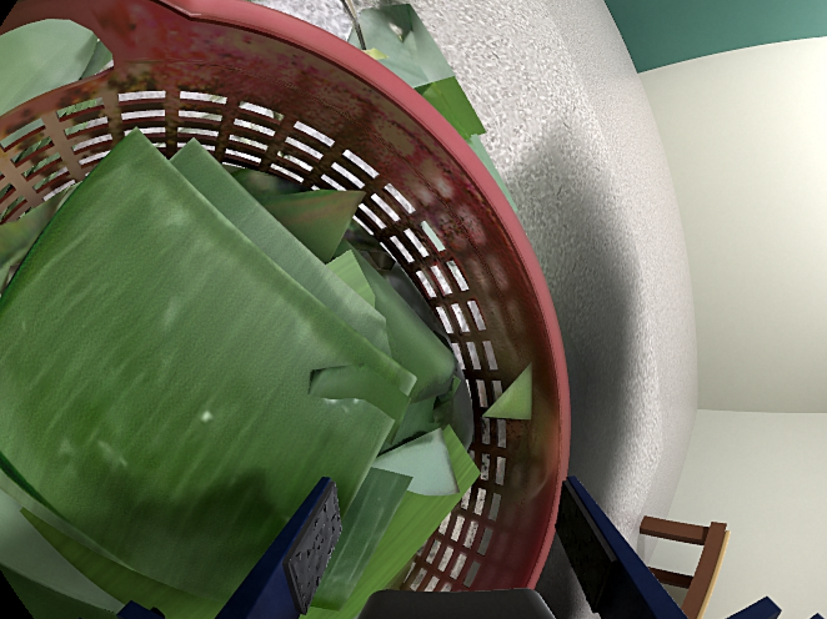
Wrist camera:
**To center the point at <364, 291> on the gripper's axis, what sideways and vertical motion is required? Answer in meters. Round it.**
Left by 0.05 m, then up by 0.09 m.

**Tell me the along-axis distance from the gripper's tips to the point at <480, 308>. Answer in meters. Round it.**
0.12 m.

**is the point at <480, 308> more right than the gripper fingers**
Yes.

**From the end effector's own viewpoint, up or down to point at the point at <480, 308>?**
Up.

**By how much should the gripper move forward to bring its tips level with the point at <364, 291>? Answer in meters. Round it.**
0.07 m.

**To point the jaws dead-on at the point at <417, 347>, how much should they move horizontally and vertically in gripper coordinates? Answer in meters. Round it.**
Left by 0.02 m, then up by 0.05 m.

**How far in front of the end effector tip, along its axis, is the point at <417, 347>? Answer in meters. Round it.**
0.09 m.

